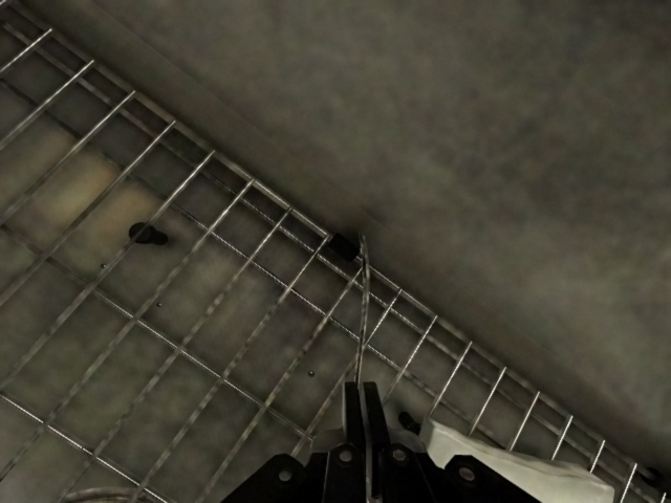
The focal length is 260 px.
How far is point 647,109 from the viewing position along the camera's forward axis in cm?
4.3

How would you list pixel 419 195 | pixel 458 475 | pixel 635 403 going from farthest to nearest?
pixel 635 403 > pixel 419 195 > pixel 458 475

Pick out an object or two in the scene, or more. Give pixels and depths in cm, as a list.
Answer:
- sink grid [351, 254]: 15.1 cm

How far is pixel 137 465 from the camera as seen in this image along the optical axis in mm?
150

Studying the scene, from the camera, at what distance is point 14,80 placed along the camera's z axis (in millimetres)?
154

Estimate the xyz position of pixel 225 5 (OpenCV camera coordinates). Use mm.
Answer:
(-33, -75, 79)

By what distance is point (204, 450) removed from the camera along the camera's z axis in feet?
0.51

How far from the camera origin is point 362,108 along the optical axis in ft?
0.26

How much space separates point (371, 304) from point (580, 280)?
0.11m

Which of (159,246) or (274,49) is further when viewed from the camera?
(159,246)

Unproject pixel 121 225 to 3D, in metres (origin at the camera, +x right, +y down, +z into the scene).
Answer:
(-0.131, -0.016, 0.157)

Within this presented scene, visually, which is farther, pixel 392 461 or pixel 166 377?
pixel 166 377

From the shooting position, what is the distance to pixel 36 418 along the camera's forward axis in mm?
123

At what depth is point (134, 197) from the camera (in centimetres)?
15.9

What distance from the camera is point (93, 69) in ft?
0.51

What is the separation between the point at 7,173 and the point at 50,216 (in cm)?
3.4

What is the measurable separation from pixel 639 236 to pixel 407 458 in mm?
85

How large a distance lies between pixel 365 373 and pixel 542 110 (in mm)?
162
